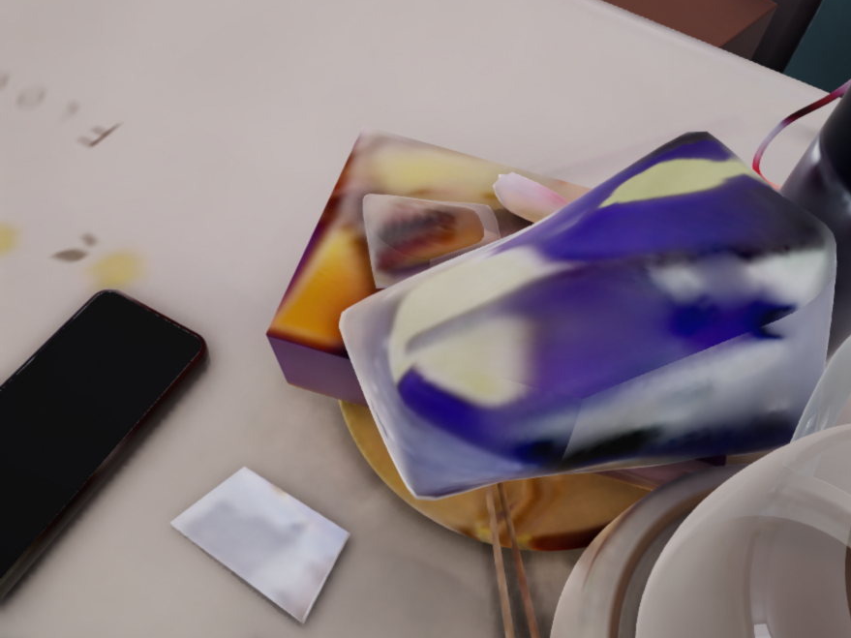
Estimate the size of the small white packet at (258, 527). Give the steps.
Real span ≈ 7.8 cm
Endpoints: (210, 492), (326, 578)
Span in the image = √((326 - 210)² + (578 - 492)²) = 144 px
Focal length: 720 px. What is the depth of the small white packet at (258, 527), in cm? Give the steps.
Depth = focal length · real span / span in the image = 720 · 7.8 / 144 = 39.0 cm
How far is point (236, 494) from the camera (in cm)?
38.3
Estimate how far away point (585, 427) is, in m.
0.282
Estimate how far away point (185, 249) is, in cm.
46.2
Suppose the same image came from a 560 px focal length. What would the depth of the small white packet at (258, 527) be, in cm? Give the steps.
Depth = focal length · real span / span in the image = 560 · 7.8 / 144 = 30.3 cm
